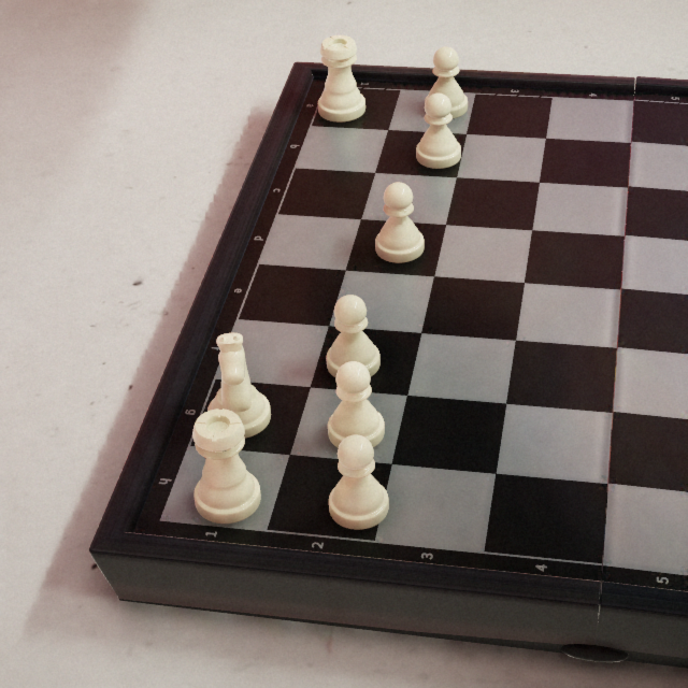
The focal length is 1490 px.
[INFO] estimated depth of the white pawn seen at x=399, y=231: 45 cm
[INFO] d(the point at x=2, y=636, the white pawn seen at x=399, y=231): 17 cm
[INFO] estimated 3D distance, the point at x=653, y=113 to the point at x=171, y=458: 22 cm
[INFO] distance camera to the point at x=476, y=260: 45 cm
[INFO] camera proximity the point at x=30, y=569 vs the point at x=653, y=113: the point at x=30, y=569
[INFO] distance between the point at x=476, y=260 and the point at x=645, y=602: 14 cm
